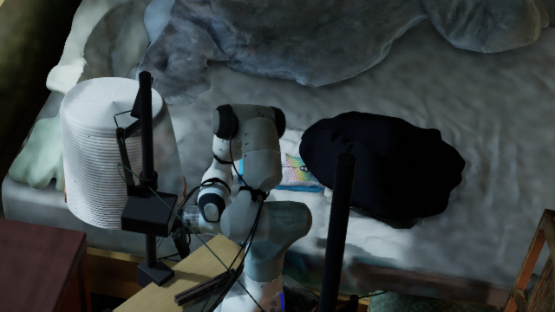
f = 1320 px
the point at (152, 174) depth from viewpoint: 372 centimeters
camera depth of the point at (146, 11): 507 centimeters
depth at the black cloth at (402, 163): 441 centimeters
the point at (202, 55) distance from lens: 491 centimeters
